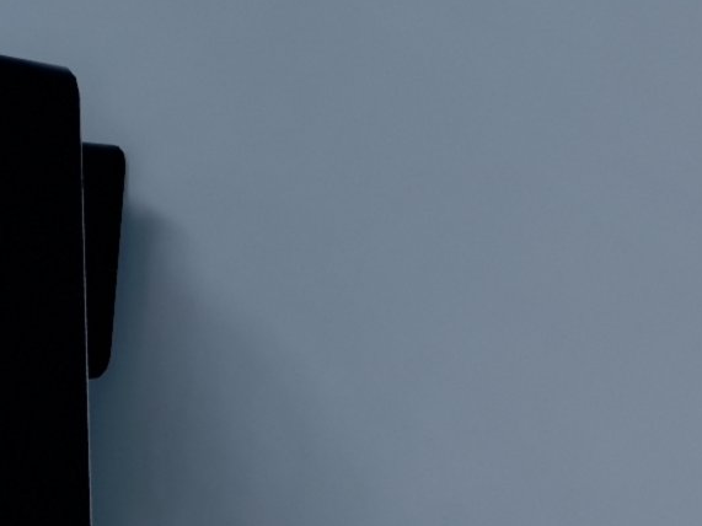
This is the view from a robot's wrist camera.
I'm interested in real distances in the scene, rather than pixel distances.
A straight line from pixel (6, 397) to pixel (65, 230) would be 26 mm long.
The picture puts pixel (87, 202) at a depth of 195 mm.
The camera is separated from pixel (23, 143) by 172 mm.
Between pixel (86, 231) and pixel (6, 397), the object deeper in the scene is pixel (86, 231).
